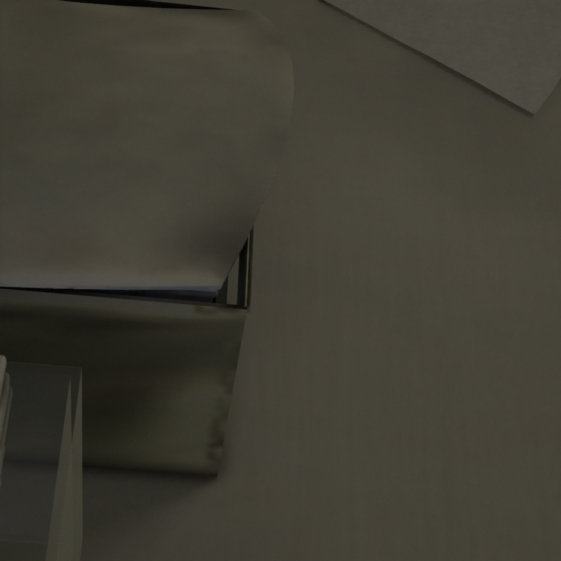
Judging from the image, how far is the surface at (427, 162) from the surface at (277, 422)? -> 163 mm
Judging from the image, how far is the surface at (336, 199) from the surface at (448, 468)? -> 142 mm
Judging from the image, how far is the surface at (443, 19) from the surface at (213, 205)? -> 292 mm
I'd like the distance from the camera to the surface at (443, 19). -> 671 mm
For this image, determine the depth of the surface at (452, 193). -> 604 mm
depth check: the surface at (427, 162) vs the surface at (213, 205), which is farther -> The surface at (427, 162)
